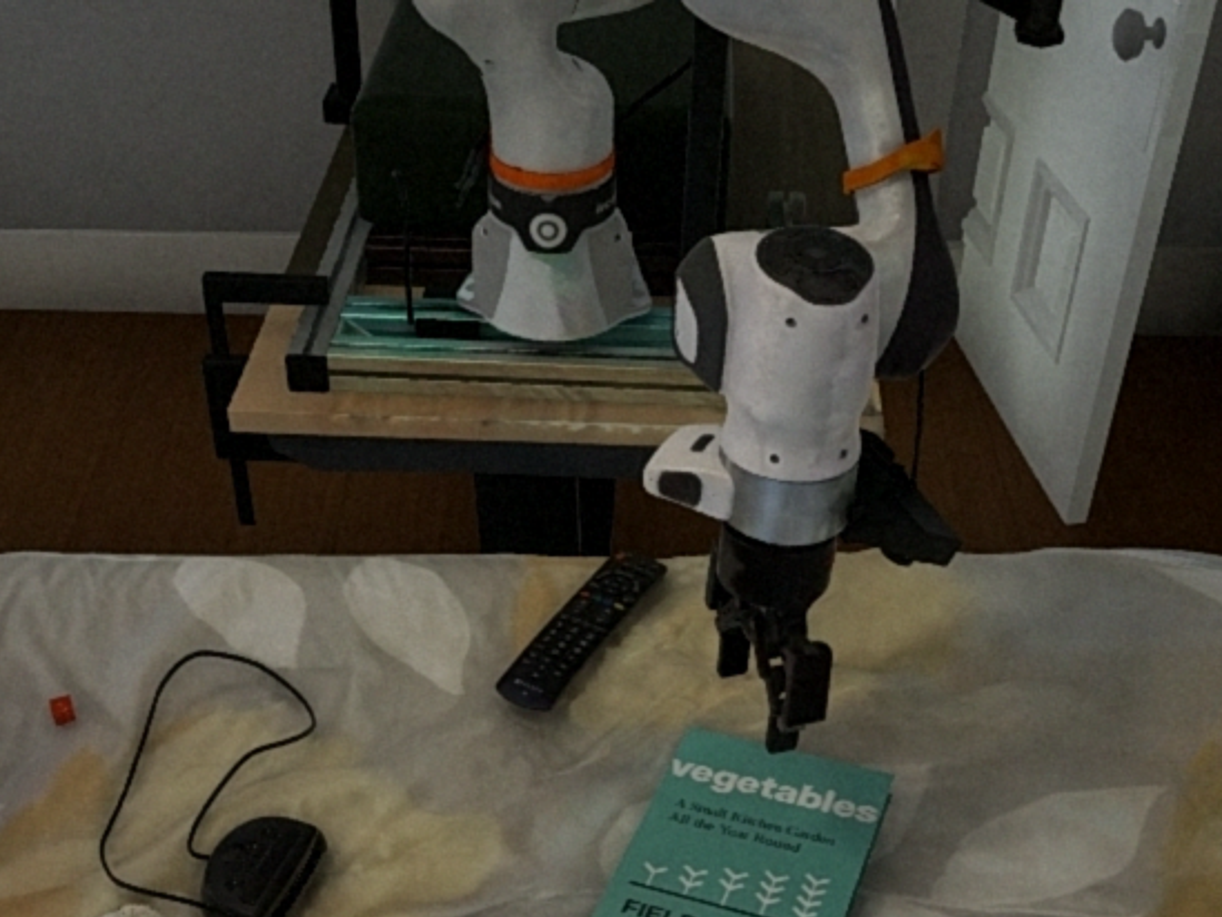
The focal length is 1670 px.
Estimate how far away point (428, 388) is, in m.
1.604
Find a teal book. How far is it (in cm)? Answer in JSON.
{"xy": [697, 871], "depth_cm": 115.8}
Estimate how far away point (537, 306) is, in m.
1.563
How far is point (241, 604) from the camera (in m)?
1.419
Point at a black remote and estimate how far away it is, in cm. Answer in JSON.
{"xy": [628, 570], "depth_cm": 142.5}
